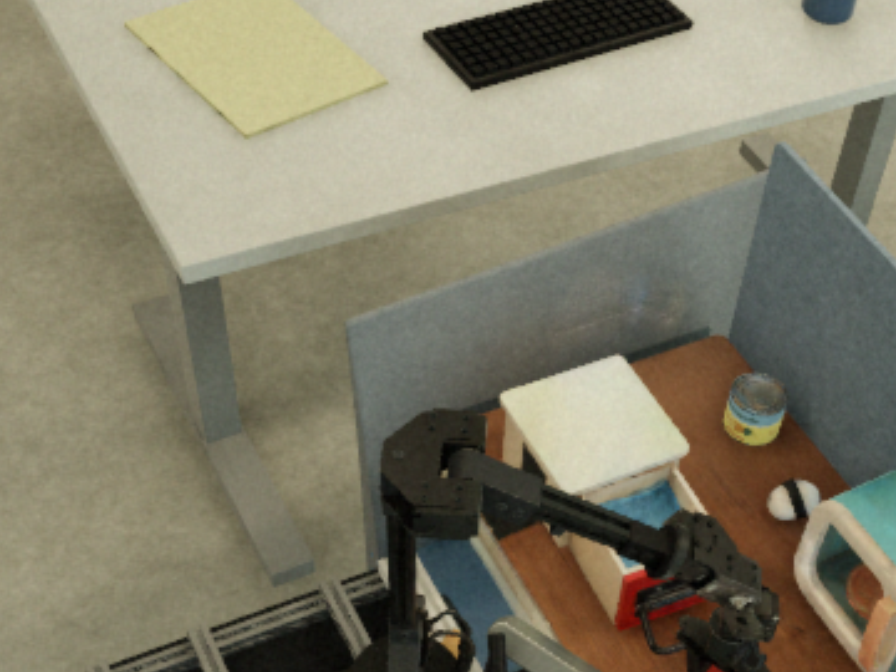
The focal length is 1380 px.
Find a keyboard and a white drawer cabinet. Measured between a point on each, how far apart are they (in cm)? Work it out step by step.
Keyboard: pixel (581, 23), depth ≈ 189.2 cm
White drawer cabinet: pixel (608, 421), depth ≈ 141.4 cm
Difference across the image ≈ 58.1 cm
Depth difference = 189.2 − 141.4 = 47.8 cm
Straight-line distance = √(difference across the image² + depth difference²) = √(58.1² + 47.8²) = 75.2 cm
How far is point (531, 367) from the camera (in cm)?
157.2
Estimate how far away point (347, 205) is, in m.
1.63
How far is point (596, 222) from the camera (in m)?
2.78
